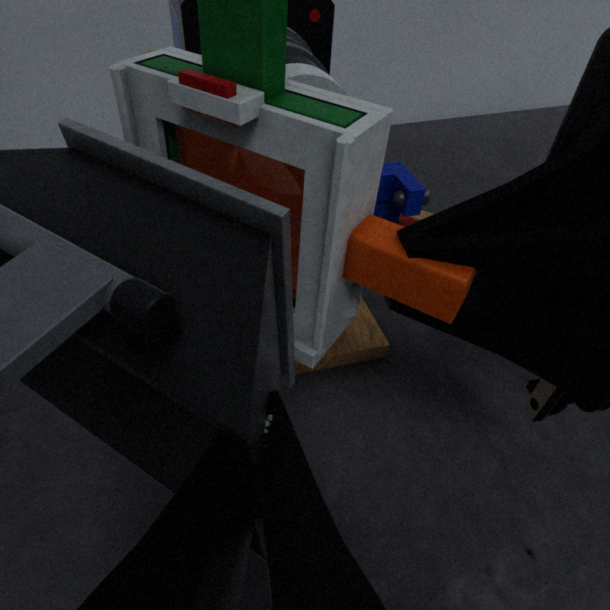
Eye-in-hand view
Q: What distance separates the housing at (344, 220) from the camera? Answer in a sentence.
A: It's about 0.129m away.
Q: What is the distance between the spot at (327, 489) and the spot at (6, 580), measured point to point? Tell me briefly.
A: Close to 0.153m.
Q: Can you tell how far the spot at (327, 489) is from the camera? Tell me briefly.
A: Approximately 0.250m.
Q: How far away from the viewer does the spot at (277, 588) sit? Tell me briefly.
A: Estimated at 0.061m.
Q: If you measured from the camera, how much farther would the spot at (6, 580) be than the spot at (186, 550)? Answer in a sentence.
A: The spot at (6, 580) sits 0.145m further back.
